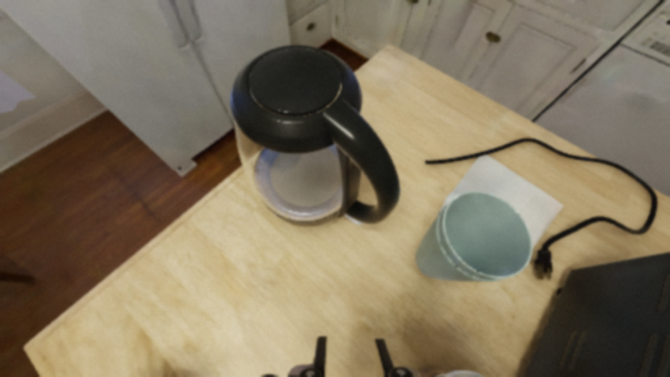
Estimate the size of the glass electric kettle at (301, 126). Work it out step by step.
Physical size: about 22.1 cm
Opposite edges: (268, 50), (341, 218)
Size in pixels = sqrt((341 - 268)^2 + (218 - 50)^2) = 183 px
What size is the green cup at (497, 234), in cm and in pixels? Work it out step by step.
Physical size: about 9.0 cm
Opposite edges: (438, 234), (530, 234)
Size in pixels = 530 - 438 = 92 px
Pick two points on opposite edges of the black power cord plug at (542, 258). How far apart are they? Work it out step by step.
Physical size: about 4.3 cm
Opposite edges: (541, 244), (544, 274)
Size in pixels = sqrt((544 - 541)^2 + (274 - 244)^2) = 30 px
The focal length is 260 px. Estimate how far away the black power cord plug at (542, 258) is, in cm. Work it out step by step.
Depth = focal length * physical size / size in pixels = 260 * 4.3 / 30 = 37.3 cm
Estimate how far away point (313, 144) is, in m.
0.22
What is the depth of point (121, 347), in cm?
32.3
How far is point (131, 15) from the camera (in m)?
0.80
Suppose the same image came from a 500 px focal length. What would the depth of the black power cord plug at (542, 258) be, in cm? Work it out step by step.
Depth = focal length * physical size / size in pixels = 500 * 4.3 / 30 = 71.7 cm
